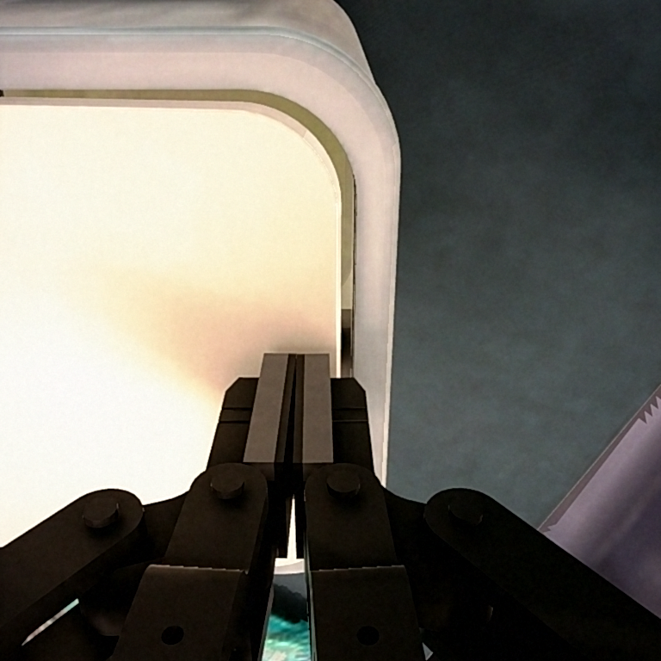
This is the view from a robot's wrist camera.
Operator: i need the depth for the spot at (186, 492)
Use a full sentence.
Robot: In camera coordinates, the spot at (186, 492) has a depth of 11.7 cm.
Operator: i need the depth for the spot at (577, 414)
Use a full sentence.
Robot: In camera coordinates, the spot at (577, 414) has a depth of 37.4 cm.
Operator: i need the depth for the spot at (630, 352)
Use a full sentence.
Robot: In camera coordinates, the spot at (630, 352) has a depth of 35.6 cm.
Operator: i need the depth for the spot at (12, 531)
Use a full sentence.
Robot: In camera coordinates, the spot at (12, 531) has a depth of 18.7 cm.
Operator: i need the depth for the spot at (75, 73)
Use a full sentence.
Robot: In camera coordinates, the spot at (75, 73) has a depth of 13.2 cm.
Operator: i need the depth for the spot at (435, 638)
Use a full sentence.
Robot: In camera coordinates, the spot at (435, 638) has a depth of 11.2 cm.
